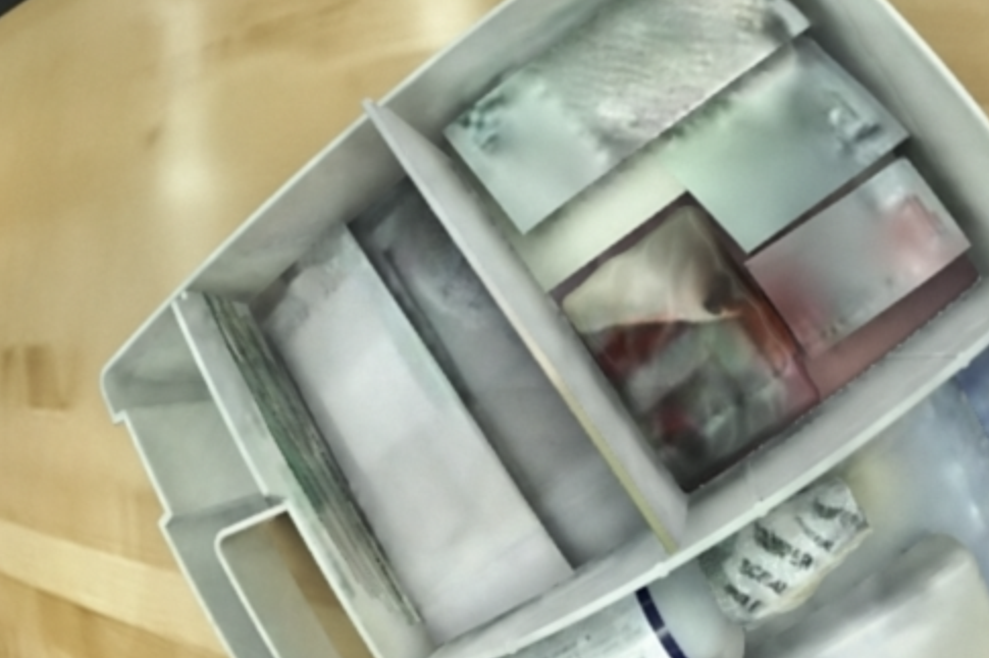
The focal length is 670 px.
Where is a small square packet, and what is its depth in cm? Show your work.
Pixel: (651, 339)
Endpoints: (626, 250), (755, 443)
Apparent span = sqrt((755 - 626)^2 + (443 - 250)^2) = 232 px
Physical span: about 4.9 cm
Depth = focal length * physical span / apparent span = 670 * 4.9 / 232 = 14.2 cm
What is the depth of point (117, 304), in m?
0.215
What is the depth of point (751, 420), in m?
0.130
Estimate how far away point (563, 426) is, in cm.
14.3
